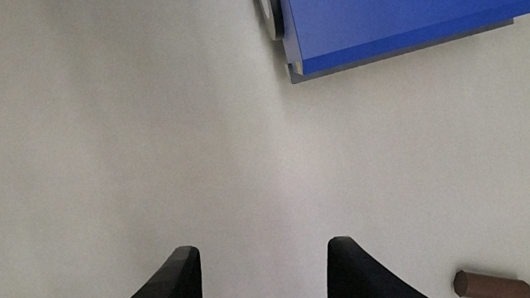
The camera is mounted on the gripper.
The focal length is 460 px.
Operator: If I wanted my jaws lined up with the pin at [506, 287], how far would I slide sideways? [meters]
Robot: Right: 0.137m.
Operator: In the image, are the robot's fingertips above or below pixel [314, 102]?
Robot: Below.
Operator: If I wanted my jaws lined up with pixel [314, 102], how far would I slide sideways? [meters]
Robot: Right: 0.031m.
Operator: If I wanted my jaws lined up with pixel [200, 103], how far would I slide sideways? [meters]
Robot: Left: 0.027m.
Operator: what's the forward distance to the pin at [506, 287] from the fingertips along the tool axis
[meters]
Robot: Approx. 0.106m.
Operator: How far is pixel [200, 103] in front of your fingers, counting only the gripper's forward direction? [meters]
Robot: Approx. 0.122m.
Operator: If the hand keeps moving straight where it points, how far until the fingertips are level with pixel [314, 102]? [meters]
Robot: Approx. 0.125m.
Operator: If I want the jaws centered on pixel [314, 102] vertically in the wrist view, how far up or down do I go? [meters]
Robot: Up: 0.017m.
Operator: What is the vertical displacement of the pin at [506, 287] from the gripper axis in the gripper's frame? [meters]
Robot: Down: 0.082m.
